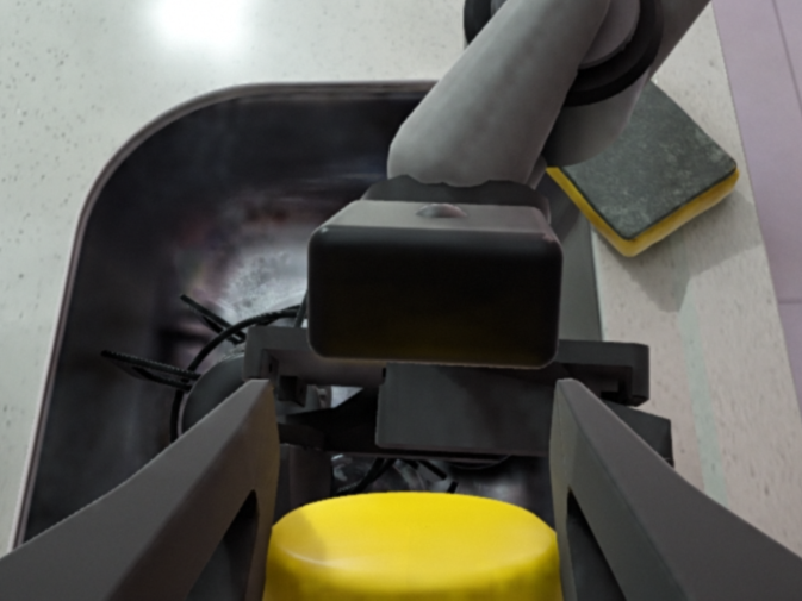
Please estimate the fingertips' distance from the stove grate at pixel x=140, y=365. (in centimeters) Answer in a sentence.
The stove grate at pixel x=140, y=365 lies roughly 41 centimeters from the fingertips.
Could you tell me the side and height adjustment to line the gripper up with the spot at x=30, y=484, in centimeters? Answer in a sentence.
Pointing the fingers straight at the spot at x=30, y=484 calls for a shift of 20 centimeters left and 23 centimeters down.
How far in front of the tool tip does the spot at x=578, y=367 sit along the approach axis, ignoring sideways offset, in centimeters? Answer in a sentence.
Counting only the direction the gripper points, the spot at x=578, y=367 is ahead of the jaw tips by 8 centimeters.
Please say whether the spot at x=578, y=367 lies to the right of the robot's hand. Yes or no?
yes
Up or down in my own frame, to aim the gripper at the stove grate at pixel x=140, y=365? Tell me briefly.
Shift down.
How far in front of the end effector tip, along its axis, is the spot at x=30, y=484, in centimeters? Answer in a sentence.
The along-axis distance from the fingertips to the spot at x=30, y=484 works out to 21 centimeters.
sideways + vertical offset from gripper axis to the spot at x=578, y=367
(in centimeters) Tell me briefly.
The gripper should go 4 centimeters right and 5 centimeters down.
